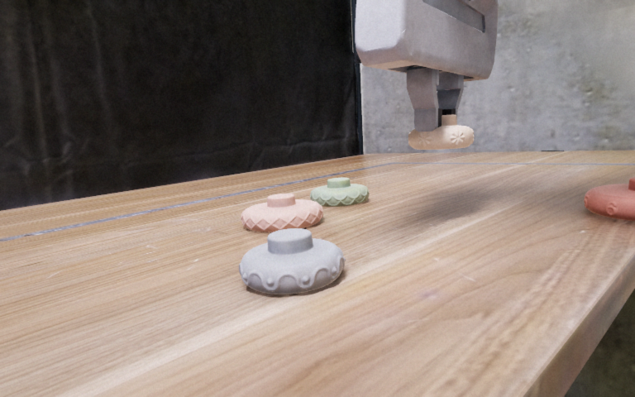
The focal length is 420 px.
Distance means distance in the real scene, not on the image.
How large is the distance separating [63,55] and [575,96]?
931mm

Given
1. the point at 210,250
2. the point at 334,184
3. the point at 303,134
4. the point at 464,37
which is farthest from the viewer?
the point at 303,134

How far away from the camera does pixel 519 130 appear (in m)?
0.920

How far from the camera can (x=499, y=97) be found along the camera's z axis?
3.082 feet

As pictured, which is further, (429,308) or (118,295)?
(118,295)

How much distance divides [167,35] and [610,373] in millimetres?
1108

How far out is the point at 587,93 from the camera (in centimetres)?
81.8

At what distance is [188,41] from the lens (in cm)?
80.8

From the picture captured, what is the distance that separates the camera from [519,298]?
196mm

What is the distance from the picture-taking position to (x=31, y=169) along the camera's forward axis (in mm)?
654

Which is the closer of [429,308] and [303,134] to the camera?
[429,308]

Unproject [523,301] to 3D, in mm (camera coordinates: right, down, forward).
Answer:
(95, 47, 193)

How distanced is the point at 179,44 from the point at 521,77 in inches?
27.90

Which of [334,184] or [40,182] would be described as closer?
[334,184]

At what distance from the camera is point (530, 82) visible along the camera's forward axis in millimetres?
889

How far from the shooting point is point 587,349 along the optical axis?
181 millimetres

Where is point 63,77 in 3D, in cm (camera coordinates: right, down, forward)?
(-40.5, -19.3, 66.8)

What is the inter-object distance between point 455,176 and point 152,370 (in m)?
0.532

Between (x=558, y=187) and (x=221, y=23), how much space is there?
0.696 m

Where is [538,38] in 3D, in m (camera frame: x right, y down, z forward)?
(0.456, -0.330, 0.865)

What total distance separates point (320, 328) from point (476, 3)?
0.311 metres

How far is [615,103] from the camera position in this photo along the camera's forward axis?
31.05 inches

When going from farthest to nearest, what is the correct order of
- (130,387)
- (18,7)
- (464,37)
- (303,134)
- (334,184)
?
(303,134)
(18,7)
(334,184)
(464,37)
(130,387)
